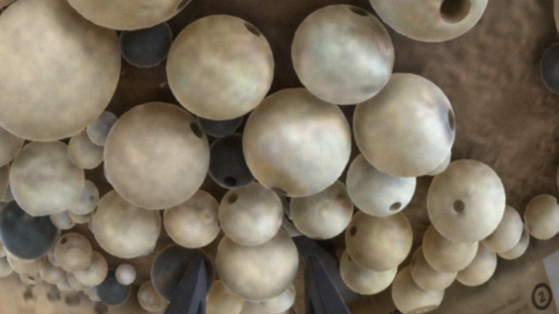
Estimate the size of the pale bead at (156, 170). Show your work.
Actual size ≈ 2.4 cm
Edges: (156, 102), (156, 209)
Size in the image = 209 − 102 = 107 px
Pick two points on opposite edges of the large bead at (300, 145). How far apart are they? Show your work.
Actual size ≈ 2.3 cm
Edges: (249, 117), (343, 169)
Size in the image = √((343 − 249)² + (169 − 117)²) = 107 px
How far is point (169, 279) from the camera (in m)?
0.119
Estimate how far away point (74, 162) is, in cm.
8.0
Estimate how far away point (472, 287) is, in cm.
13.2
